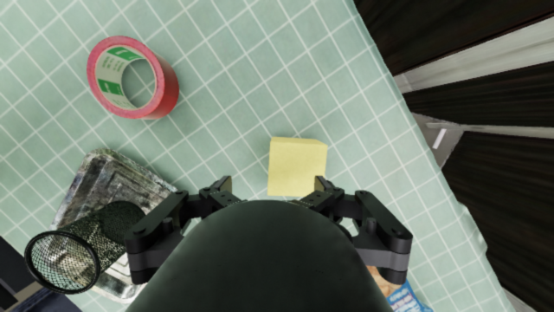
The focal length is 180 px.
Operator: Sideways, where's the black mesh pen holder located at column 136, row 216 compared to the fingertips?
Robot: Roughly 23.9 cm to the left.
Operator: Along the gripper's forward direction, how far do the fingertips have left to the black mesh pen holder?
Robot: 10.2 cm or so.
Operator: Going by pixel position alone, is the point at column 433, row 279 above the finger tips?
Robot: Nope.
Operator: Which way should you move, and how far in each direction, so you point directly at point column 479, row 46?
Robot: Roughly 33.3 cm to the right and 18.4 cm up.
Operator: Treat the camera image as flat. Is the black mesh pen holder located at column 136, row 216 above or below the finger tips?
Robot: The black mesh pen holder located at column 136, row 216 appears below the finger tips in the camera image.
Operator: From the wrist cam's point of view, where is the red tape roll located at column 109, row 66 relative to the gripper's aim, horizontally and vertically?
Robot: Slide 22.6 cm to the left and 13.8 cm up.
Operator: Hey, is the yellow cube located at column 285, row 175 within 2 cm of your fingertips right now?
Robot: nope
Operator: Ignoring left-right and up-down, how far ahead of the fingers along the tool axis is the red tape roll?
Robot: Approx. 8.2 cm.
